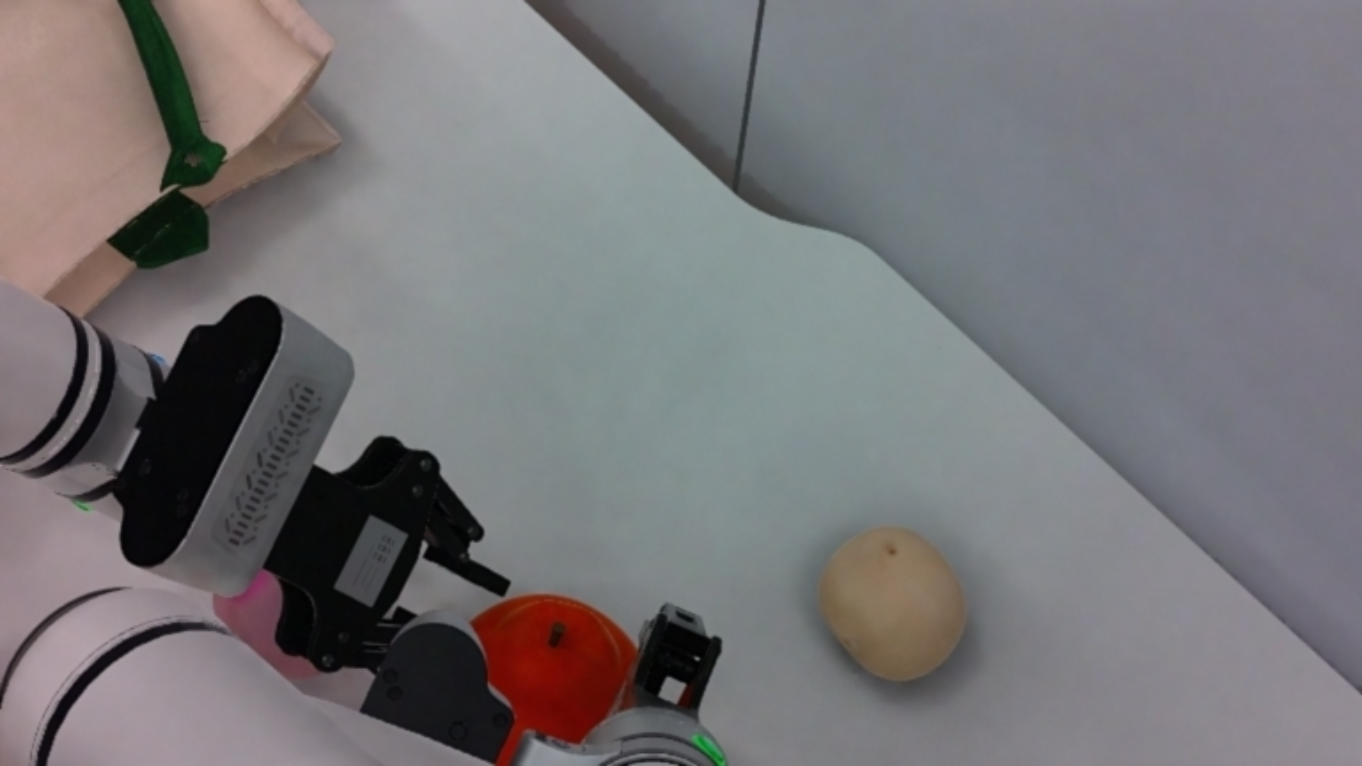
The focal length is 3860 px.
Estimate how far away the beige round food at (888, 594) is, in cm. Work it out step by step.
True size ~ 6.0 cm
Edges: (847, 542), (941, 661)
Size in pixels = sqrt((941 - 847)**2 + (661 - 542)**2) = 152 px
Distance from the camera = focal length * true size / size in pixels = 3860 * 6.0 / 152 = 152.4 cm
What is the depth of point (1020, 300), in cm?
156.4
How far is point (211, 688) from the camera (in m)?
0.949
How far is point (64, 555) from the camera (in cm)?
155.7
